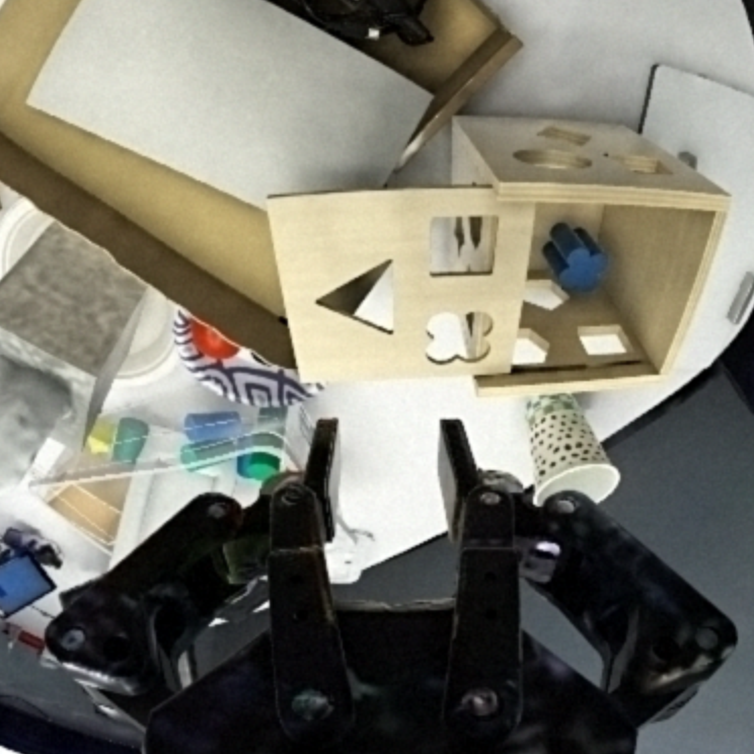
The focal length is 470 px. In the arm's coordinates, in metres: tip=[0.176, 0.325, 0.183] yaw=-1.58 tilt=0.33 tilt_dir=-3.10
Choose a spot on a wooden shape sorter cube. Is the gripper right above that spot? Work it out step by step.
Wooden shape sorter cube: at (313, 244)
Where the gripper would land: (381, 210)
Offset right in the picture ≈ -0.035 m
Offset up in the picture ≈ 0.016 m, after correcting for the viewing angle (in raw pixels, the point is below the landing spot)
Picture right, in the arm's axes = (cos(yaw), sin(yaw)) = (cos(-1.58), sin(-1.58)) = (-0.009, -1.000)
Picture up, in the arm's axes = (-sin(yaw), cos(yaw)) = (1.000, -0.009)
Move = offset right × picture right + offset up × picture up = -0.035 × (-0.009, -1.000) + 0.016 × (1.000, -0.009) = (0.016, 0.035) m
Goal = tip + move = (0.176, 0.325) + (0.016, 0.035) = (0.192, 0.360) m
Distance to move = √(0.016² + 0.035²) = 0.038 m
Lined up (within 0.02 m)? 0.038 ≥ 0.02, so no
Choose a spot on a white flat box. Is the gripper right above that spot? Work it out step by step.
White flat box: at (234, 104)
Where the gripper would land: (381, 210)
Offset right in the picture ≈ -0.087 m
Offset up in the picture ≈ 0.078 m
Picture right, in the arm's axes = (cos(yaw), sin(yaw)) = (cos(-1.58), sin(-1.58)) = (-0.009, -1.000)
Picture up, in the arm's axes = (-sin(yaw), cos(yaw)) = (1.000, -0.009)
Move = offset right × picture right + offset up × picture up = -0.087 × (-0.009, -1.000) + 0.078 × (1.000, -0.009) = (0.079, 0.086) m
Goal = tip + move = (0.176, 0.325) + (0.079, 0.086) = (0.255, 0.411) m
Distance to move = √(0.079² + 0.086²) = 0.117 m
Lined up (within 0.02 m)? 0.117 ≥ 0.02, so no
